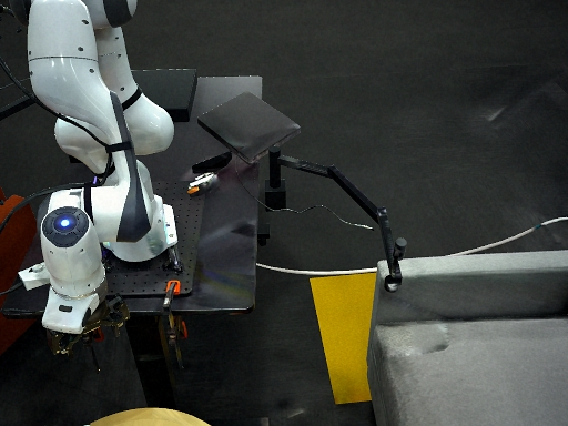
the spot at x=119, y=405 or the spot at x=561, y=361 farther away = spot at x=119, y=405
the spot at x=80, y=17 z-depth (m) = 0.98
lens-to-spot at x=346, y=389 distance (m) = 2.13
viewer distance to the spot at x=245, y=298 (m) = 1.46
the spot at x=559, y=307 depth from viewpoint (m) = 1.83
the spot at x=7, y=261 depth estimate (m) = 1.95
